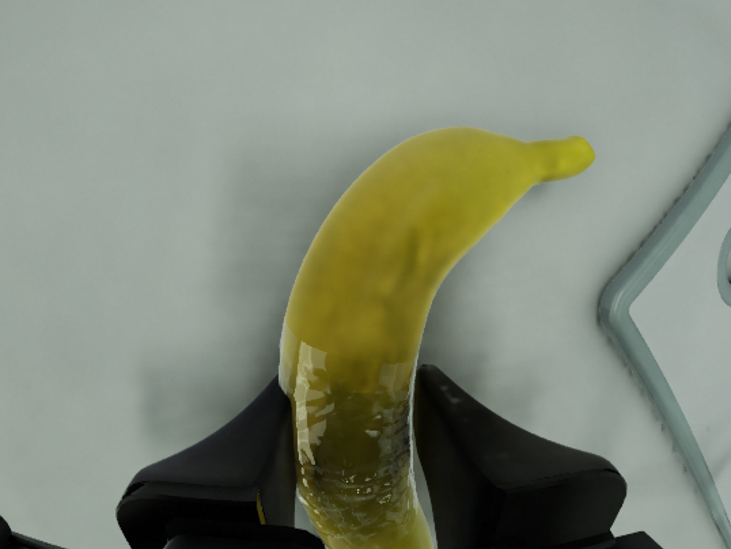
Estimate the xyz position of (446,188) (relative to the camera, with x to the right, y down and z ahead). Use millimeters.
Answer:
(18, -19, 88)

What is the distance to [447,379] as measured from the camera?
0.104 metres

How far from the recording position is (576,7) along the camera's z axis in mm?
127

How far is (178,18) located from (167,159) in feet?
0.181

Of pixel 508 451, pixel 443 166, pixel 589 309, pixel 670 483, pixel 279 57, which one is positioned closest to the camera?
pixel 508 451

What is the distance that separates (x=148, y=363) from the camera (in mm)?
145

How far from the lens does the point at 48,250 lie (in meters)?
0.135

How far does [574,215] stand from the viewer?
0.142m

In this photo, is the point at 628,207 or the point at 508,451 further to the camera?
the point at 628,207

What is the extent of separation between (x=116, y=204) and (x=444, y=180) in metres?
0.120

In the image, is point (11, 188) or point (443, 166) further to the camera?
point (11, 188)

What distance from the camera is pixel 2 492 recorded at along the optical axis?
15.6cm

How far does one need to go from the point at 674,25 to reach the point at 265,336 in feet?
0.739

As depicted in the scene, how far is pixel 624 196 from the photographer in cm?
14.1

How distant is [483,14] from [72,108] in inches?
6.35

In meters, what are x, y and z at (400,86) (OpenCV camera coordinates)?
(0.012, -0.065, 0.132)

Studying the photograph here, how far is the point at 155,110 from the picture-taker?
0.422 feet
